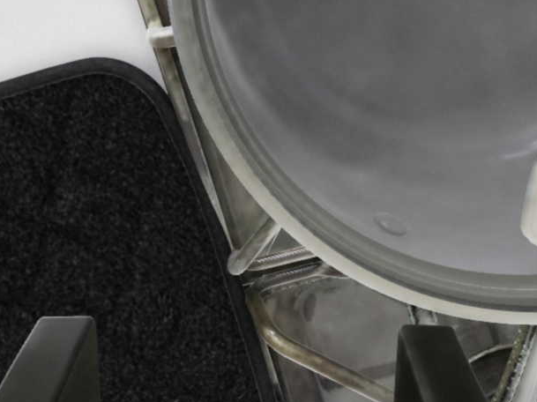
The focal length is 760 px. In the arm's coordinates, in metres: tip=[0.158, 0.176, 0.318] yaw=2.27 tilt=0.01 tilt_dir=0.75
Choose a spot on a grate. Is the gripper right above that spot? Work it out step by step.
Grate: at (258, 240)
Where the gripper would land: (253, 58)
Offset right in the image ≈ 0.002 m
Offset up in the image ≈ -0.057 m
Image right, in the arm's axes = (cos(yaw), sin(yaw)) = (cos(2.27), sin(2.27)) = (-0.644, 0.765)
Image up, in the arm's axes = (-sin(yaw), cos(yaw)) = (-0.765, -0.644)
Move = offset right * image right + offset up * image up = 0.002 * (-0.644, 0.765) + (-0.057) * (-0.765, -0.644) = (0.042, 0.038) m
New position = tip + move = (0.158, 0.176) + (0.042, 0.038) = (0.200, 0.214) m
Length of the move = sqrt(0.042^2 + 0.038^2) = 0.057 m
Lined up (within 0.02 m)? 0.057 >= 0.02, so no
